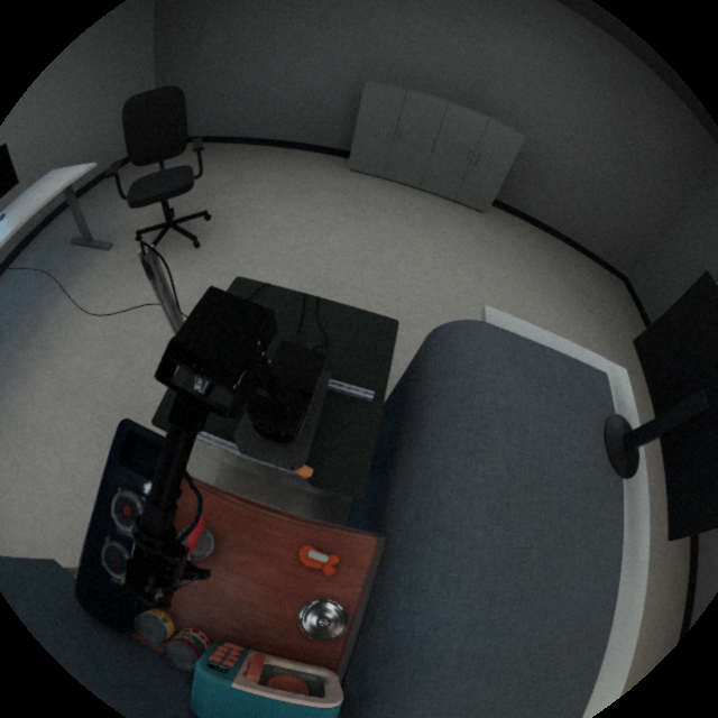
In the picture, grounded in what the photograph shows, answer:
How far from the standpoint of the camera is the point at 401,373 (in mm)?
1520

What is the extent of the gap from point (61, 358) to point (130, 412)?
741 millimetres

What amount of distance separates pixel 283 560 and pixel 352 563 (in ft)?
0.427

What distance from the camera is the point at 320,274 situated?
5.899ft

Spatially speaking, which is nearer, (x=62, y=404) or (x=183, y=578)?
(x=183, y=578)

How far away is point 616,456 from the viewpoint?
1.805 feet

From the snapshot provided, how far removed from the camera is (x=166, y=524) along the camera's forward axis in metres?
0.193

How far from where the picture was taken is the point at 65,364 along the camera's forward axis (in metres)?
1.126

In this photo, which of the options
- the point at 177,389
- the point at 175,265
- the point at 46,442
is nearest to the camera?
the point at 177,389

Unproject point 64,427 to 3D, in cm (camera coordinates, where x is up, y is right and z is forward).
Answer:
(-36.2, -154.4, 96.1)

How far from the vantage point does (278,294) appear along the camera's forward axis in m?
0.818

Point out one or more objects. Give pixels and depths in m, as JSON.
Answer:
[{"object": "silver lid", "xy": [328, 622], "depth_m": 0.378}, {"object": "orange toy", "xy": [328, 561], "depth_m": 0.452}]

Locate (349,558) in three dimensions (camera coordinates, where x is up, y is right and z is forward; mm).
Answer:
(-375, -18, 468)

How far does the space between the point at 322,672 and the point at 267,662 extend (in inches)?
3.91

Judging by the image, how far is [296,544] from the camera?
18.31 inches

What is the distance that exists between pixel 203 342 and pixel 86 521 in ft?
4.832

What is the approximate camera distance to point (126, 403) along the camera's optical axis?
1133 mm

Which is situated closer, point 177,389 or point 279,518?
point 177,389
